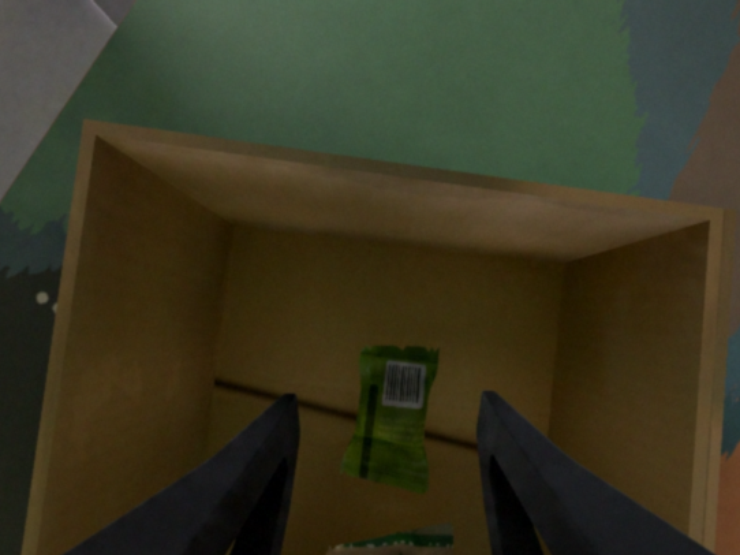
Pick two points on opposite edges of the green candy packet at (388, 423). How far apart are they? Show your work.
Actual size ~ 5.6 cm
Opposite edges: (383, 483), (395, 345)
Apparent size = sqrt((395 - 383)**2 + (483 - 345)**2) = 139 px
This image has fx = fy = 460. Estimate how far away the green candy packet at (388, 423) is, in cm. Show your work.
Depth = focal length * actual size / apparent size = 460 * 5.6 / 139 = 18.5 cm
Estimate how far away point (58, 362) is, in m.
0.096
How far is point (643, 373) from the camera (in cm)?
12.5
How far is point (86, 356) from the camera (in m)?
0.104
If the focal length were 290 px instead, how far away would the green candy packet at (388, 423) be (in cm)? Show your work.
Depth = focal length * actual size / apparent size = 290 * 5.6 / 139 = 11.7 cm
